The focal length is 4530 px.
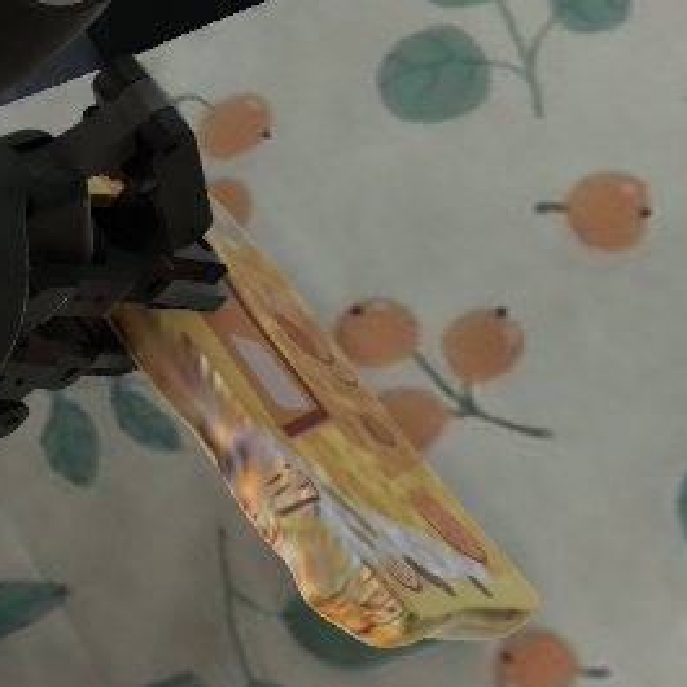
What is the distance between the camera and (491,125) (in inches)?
48.41

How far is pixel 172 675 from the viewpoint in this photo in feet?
3.79

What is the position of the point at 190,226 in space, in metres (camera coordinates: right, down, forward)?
(-0.036, -0.027, 1.065)

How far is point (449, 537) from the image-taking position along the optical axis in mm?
1123

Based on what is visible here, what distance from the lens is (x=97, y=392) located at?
1189 mm

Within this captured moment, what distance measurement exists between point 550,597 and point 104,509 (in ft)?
0.39

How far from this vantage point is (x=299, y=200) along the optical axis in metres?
1.22

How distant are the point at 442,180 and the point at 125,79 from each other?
0.21m

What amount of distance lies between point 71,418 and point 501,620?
0.14 metres

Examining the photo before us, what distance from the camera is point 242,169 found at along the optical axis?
1.22 meters

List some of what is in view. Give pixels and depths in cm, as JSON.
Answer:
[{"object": "yellow snack packet", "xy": [356, 512], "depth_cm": 108.9}]

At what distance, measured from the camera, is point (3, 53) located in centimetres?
82.7

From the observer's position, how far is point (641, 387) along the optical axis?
1197mm

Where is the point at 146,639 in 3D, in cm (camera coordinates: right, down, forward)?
(-5.0, 7.5, 115.8)
